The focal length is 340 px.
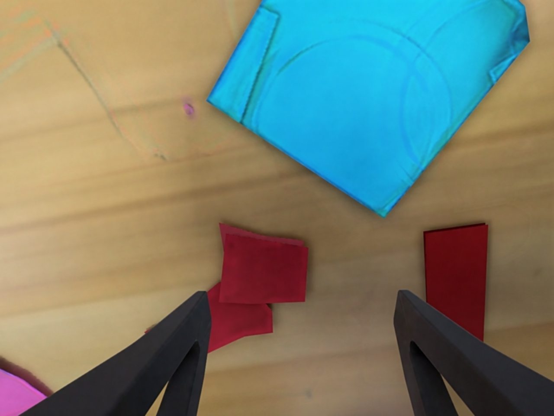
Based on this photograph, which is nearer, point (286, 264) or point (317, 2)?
point (317, 2)

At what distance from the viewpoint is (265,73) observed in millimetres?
134

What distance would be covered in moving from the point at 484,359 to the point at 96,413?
0.069m

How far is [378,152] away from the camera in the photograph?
0.468ft

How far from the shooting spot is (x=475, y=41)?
5.04 inches

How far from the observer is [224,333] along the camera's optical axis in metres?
0.177

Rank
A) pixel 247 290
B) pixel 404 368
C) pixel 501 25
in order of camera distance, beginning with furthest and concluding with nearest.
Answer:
pixel 247 290
pixel 501 25
pixel 404 368

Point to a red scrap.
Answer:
(245, 278)

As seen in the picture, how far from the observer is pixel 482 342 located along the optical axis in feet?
0.235

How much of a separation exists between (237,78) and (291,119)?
0.027m

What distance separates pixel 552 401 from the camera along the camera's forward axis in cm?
5.3

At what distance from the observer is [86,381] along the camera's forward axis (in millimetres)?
61

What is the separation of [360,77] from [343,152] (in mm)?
30

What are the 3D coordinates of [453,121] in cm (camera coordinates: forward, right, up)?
(13.8, 7.1, 3.5)

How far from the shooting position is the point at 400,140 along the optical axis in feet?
0.462

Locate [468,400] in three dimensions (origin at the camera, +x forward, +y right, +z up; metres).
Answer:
(0.066, 0.037, -0.037)

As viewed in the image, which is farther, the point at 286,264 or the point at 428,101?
the point at 286,264
